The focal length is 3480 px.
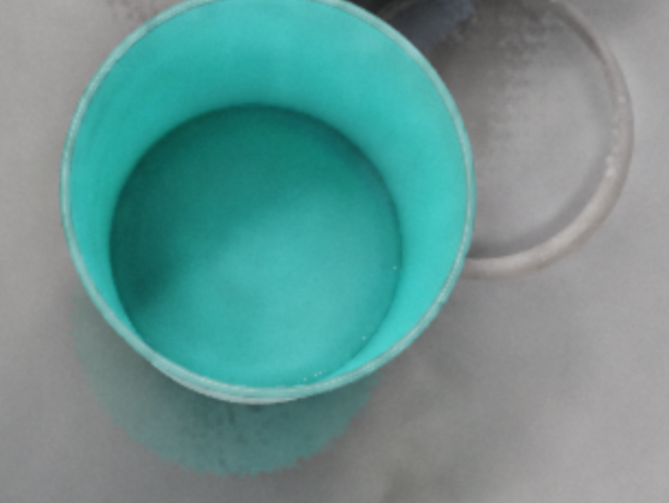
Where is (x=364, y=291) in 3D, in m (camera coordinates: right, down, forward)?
(0.004, 0.005, 0.469)

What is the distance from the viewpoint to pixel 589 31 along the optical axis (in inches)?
18.81

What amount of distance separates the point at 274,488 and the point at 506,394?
0.03 metres

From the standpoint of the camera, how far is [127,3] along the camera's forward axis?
18.68 inches

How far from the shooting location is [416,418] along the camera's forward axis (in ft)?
1.54

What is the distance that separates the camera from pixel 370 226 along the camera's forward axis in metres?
0.47

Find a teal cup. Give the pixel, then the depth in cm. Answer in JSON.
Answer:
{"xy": [197, 184], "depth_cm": 46.9}

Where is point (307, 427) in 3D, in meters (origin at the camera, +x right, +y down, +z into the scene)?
(-0.004, 0.024, 0.468)

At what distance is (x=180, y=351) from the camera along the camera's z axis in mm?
466

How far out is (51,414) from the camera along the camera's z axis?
0.47 m

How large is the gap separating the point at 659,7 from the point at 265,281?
66mm

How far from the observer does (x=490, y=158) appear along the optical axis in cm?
47.5

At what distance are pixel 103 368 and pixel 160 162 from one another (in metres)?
0.03

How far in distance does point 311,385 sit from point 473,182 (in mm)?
30

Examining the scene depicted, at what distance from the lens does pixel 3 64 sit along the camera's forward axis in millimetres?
472
